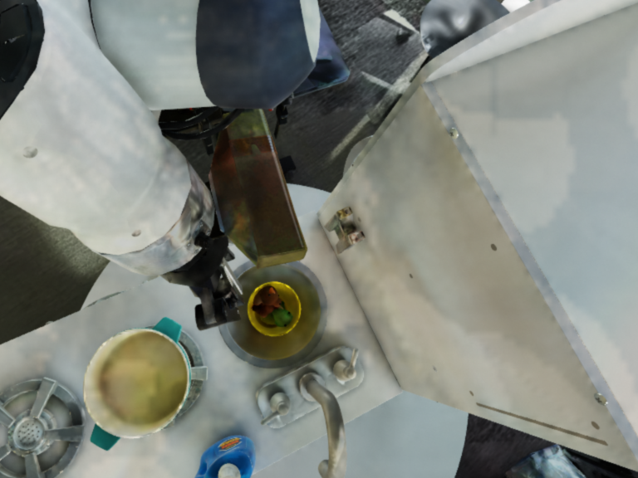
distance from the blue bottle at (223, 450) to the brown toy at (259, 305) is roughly 20 centimeters
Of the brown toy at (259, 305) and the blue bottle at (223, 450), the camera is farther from the brown toy.
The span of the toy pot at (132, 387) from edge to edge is 13 centimeters.
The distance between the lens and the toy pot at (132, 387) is 55 centimeters.
